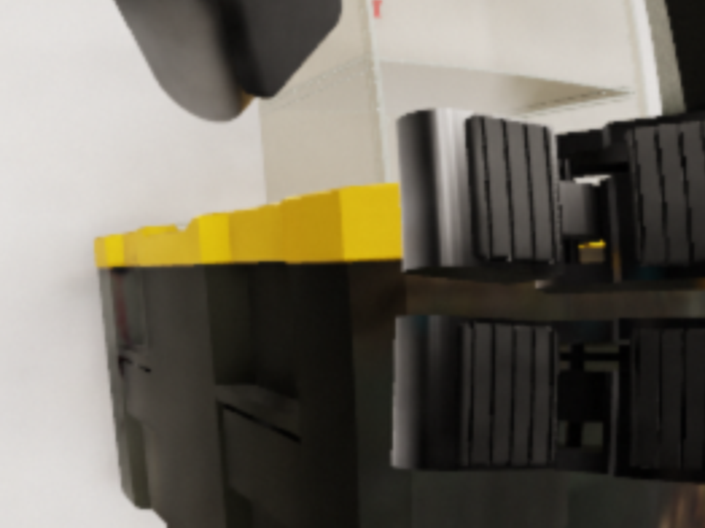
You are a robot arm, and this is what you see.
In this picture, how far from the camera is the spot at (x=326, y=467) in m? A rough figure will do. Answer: Around 0.20 metres
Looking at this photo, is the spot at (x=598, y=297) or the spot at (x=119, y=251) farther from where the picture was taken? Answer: The spot at (x=119, y=251)
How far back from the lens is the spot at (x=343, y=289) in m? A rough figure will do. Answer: Around 0.18 metres
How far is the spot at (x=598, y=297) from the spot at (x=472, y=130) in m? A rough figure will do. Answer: Around 0.13 metres
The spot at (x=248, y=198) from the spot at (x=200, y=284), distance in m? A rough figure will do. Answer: Around 0.23 metres
